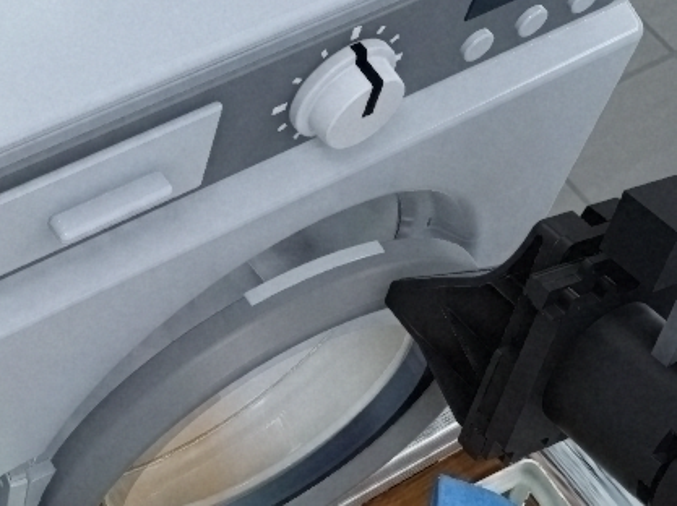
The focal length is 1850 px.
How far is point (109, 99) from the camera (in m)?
0.645
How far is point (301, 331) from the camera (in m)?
0.774
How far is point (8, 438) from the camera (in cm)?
76.4
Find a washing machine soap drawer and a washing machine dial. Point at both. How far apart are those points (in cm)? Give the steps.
Washing machine soap drawer: at (28, 226), depth ≈ 66.6 cm
Washing machine dial: at (349, 93), depth ≈ 71.3 cm
Offset in the image plane ≈ 13.0 cm
Depth offset = 71.3 − 66.6 = 4.7 cm
Distance = √(offset in the image plane² + depth offset²) = √(13.0² + 4.7²) = 13.8 cm
